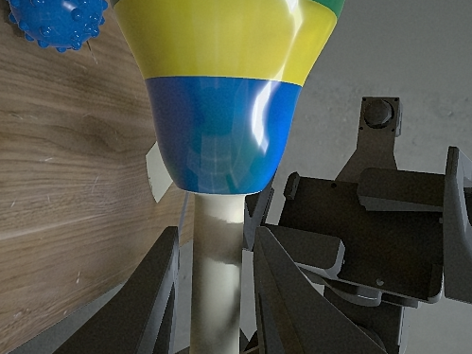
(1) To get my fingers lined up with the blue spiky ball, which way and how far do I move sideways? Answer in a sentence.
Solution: I need to move sideways to line up with the blue spiky ball, and the move is 10.3 cm left.
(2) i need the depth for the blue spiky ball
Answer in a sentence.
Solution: The blue spiky ball appears at a camera distance of 23.0 cm.
